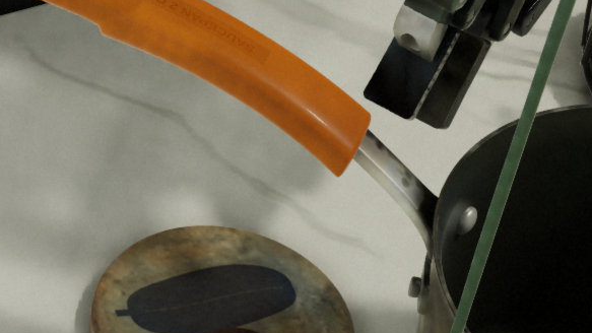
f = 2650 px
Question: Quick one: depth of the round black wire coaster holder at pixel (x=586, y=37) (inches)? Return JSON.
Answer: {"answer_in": 44.9}

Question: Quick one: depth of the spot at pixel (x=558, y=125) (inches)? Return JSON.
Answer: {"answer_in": 37.5}

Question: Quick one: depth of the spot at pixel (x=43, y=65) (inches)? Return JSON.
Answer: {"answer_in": 42.5}

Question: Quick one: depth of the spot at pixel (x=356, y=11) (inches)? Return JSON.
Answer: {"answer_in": 45.0}

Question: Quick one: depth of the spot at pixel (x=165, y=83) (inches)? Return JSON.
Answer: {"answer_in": 42.8}

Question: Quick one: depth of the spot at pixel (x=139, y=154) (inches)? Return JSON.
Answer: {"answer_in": 41.5}

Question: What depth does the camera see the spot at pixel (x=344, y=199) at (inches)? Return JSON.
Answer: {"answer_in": 41.7}

